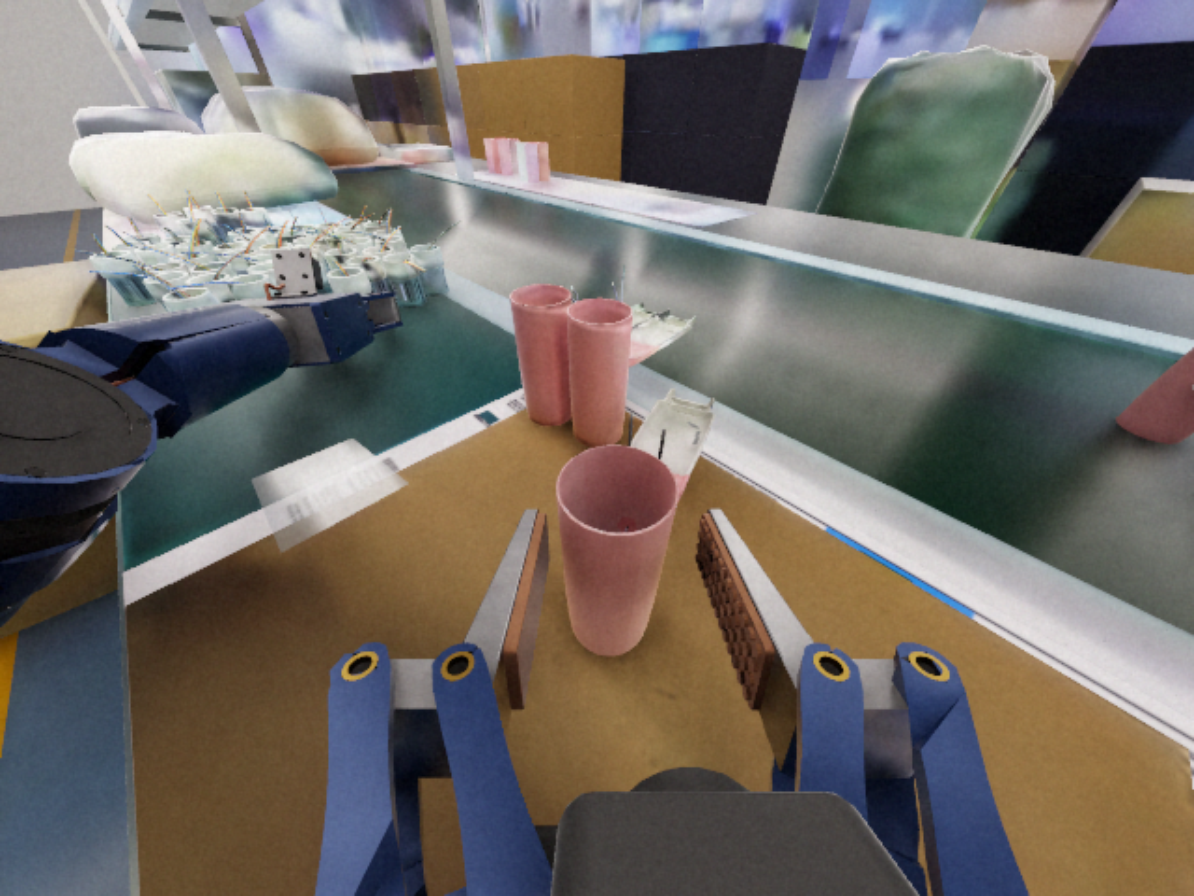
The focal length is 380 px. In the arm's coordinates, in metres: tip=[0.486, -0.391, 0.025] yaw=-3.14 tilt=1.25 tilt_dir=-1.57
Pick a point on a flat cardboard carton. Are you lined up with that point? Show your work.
Flat cardboard carton: at (829, 523)
Going straight down, the gripper lands at: (614, 612)
Gap right in the picture ~ 0.129 m
Gap up in the picture ~ 0.057 m
Picture right, in the arm's axes = (cos(yaw), sin(yaw)) = (cos(-3.14), sin(-3.14)) = (-1.000, -0.002)
Picture up, in the arm's axes = (-sin(yaw), cos(yaw)) = (0.002, -1.000)
Move = gap right * picture right + gap up * picture up = 0.129 * (-1.000, -0.002) + 0.057 * (0.002, -1.000) = (-0.129, -0.057) m
New position = tip + move = (0.486, -0.391) + (-0.129, -0.057) = (0.357, -0.448) m
Length of the move = sqrt((-0.129)**2 + (-0.057)**2) = 0.141 m
Lined up (within 0.02 m)? 0.141 >= 0.02, so no
